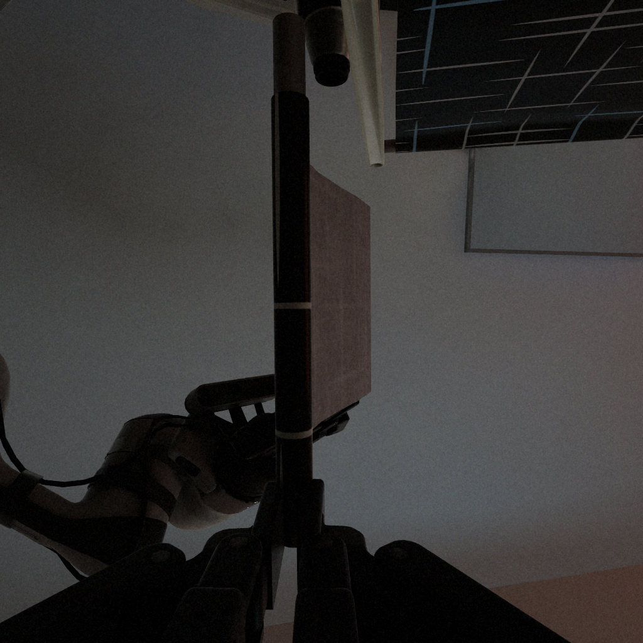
<question>What's the z-distance of the spot at (213, 634) from the camera (mm)?</question>
<answer>Estimated at 77 mm.</answer>
<question>Need depth of the spot at (382, 598) from the camera. Use mm.</question>
<answer>99 mm from the camera.</answer>
<question>At what distance from the camera does the partly rolled sheet at (303, 284) appear (mm)?</question>
<answer>144 mm from the camera.</answer>
<question>From where the camera sits, does the spot at (353, 203) lie nearer than the spot at (297, 460)?</question>
<answer>No.</answer>
<question>How far apart are the spot at (213, 634) and the partly rolled sheet at (303, 284) in real space, point to point (mm)?</question>
<answer>97 mm or so.</answer>
<question>Estimate the distance from the camera to the spot at (36, 531). Use mm.</question>
<answer>That's 422 mm.</answer>
